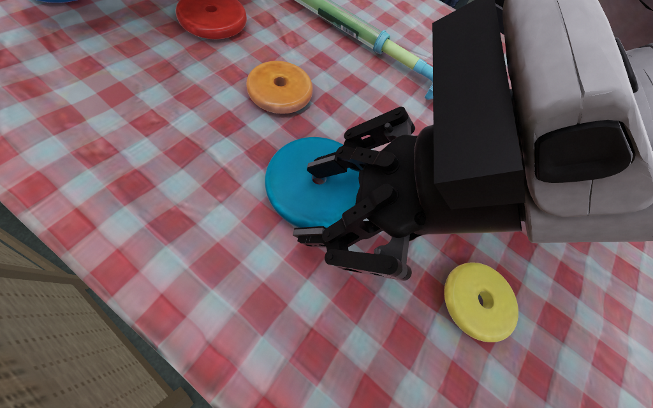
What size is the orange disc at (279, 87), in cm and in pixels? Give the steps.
Physical size ≈ 8.4 cm
Edges: (246, 87), (312, 87)
Size in pixels = 312 − 246 = 66 px
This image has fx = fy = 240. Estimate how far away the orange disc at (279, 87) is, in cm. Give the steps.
Depth = focal length × physical size / size in pixels = 240 × 8.4 / 66 = 30.5 cm
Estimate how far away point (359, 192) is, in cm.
19.5
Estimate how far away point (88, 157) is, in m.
0.257
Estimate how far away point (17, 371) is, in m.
0.434
